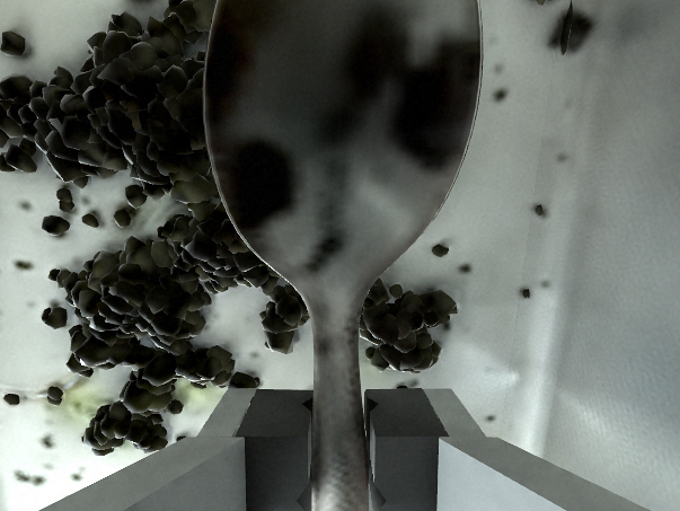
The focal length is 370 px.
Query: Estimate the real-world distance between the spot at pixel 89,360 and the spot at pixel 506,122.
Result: approx. 12.1 centimetres
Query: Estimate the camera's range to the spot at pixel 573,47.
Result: approx. 8.7 centimetres
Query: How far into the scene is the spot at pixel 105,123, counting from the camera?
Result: approx. 8.0 centimetres
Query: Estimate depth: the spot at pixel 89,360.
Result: approx. 9.4 centimetres
